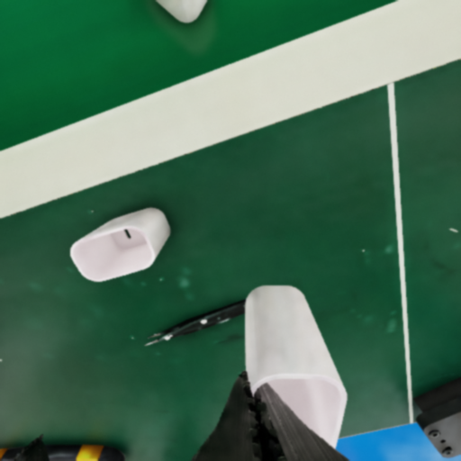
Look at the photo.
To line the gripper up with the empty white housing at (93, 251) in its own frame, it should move 96 mm to the left and 37 mm up.
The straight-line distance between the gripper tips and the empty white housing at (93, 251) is 126 mm.
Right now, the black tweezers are 123 mm from the gripper tips.
